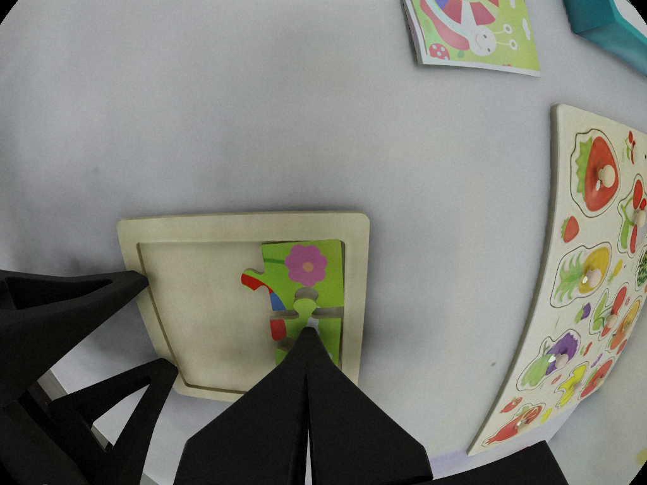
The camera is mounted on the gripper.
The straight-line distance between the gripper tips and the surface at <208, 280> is 5 cm.
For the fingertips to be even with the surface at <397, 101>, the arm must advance 1 cm.
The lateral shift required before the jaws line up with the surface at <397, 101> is 3 cm to the right.
